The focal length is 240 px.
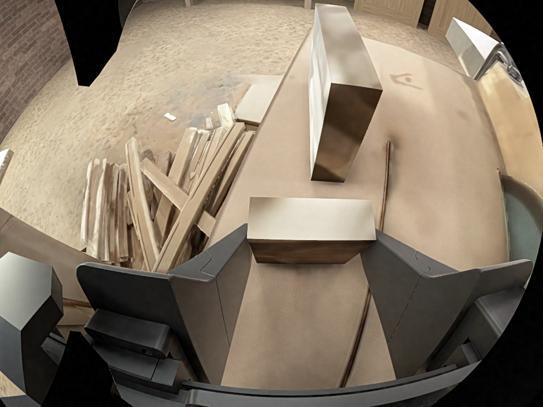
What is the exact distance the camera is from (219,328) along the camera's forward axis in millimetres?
68

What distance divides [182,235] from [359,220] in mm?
786

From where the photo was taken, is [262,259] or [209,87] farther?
[209,87]

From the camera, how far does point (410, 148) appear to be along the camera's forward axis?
17.4cm

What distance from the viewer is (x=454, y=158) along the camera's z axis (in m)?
0.170

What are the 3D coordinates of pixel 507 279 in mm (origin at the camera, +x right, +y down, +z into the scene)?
(62, 20, 40)

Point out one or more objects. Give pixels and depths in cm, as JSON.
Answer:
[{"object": "rough-edged plank", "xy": [94, 251], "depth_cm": 82.8}, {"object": "wooden block", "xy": [313, 221], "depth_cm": 9.6}, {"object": "long wooden strip", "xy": [186, 147], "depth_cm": 112.7}]

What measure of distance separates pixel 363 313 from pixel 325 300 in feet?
0.091

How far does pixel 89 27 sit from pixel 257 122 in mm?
1344

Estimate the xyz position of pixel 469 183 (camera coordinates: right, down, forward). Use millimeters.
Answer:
(168, -17, 159)

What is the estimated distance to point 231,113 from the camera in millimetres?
1348

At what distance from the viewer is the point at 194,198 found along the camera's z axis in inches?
34.24

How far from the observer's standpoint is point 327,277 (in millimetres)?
134

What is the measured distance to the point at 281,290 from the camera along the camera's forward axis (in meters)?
0.132

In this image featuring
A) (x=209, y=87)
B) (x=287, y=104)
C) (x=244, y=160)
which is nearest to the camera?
(x=244, y=160)

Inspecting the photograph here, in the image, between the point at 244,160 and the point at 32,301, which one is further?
the point at 244,160

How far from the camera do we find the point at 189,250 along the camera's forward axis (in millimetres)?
847

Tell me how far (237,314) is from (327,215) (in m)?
0.054
